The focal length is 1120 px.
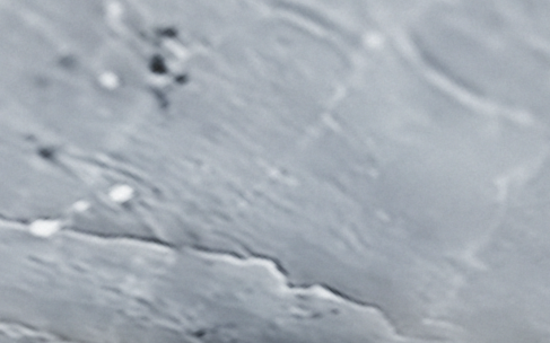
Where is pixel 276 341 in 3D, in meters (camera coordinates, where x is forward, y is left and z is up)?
(0.136, 0.000, -0.021)

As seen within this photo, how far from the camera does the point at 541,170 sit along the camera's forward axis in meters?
0.12

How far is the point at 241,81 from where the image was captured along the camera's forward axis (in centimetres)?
10.7

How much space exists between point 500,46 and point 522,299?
0.04 m

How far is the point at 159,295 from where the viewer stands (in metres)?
0.13

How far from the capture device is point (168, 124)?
111mm

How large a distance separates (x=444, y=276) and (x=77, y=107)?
4.8cm

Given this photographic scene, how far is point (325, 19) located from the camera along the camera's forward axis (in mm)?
103

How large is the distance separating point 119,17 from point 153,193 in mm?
23

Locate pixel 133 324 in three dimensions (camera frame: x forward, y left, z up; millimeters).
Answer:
(132, 17, -18)

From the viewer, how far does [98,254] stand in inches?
4.86

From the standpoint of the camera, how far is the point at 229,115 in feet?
0.36

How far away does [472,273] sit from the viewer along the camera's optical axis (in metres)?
0.13

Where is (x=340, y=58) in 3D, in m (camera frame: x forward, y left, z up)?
(0.106, -0.006, 0.011)

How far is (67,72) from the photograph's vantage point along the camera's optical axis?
0.345 ft
